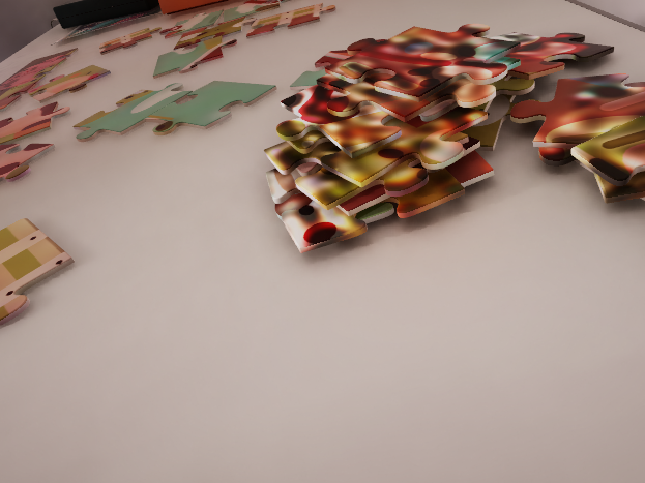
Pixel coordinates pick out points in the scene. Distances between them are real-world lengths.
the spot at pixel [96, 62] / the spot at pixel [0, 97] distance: 0.077 m
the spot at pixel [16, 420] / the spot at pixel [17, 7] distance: 0.759 m
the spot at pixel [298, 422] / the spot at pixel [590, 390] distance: 0.052 m
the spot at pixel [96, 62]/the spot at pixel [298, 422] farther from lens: The spot at pixel [96, 62]
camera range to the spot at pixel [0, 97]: 0.399 m
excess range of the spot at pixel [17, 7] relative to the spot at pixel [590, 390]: 0.612 m
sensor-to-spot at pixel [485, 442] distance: 0.088 m
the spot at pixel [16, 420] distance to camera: 0.119 m
